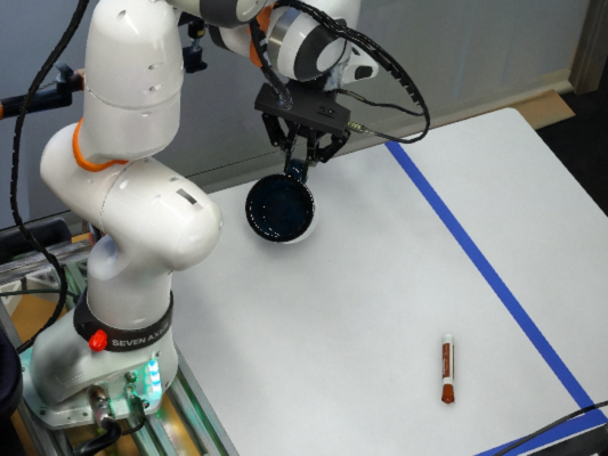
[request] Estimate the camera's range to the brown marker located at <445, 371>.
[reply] About 2.16 meters.
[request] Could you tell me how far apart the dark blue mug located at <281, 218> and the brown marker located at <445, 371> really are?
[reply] About 0.36 meters.
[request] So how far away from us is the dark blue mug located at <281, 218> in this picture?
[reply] About 2.31 meters.
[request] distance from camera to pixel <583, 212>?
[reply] About 2.43 meters.
